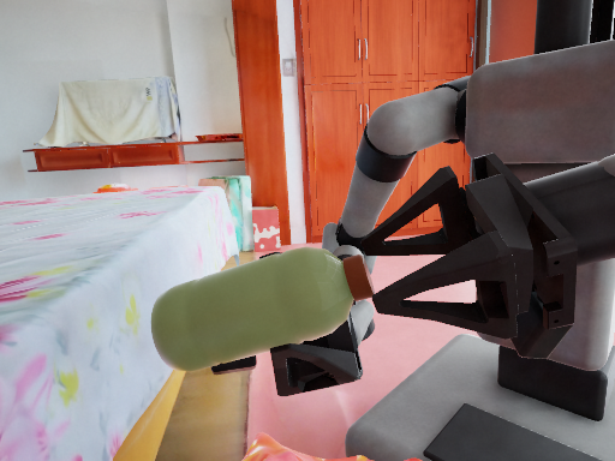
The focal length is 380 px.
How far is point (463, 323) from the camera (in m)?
0.222
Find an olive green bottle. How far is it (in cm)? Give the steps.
Location: (221, 323)
Endpoints: (152, 338), (346, 281)
Size in pixels = sqrt((346 - 152)^2 + (338 - 281)^2) = 202 px
Physical size: about 13.5 cm
Distance from the camera = focal length * physical size / size in pixels = 380 * 13.5 / 202 = 25.4 cm
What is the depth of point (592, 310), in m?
0.483
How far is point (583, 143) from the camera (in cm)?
43.6
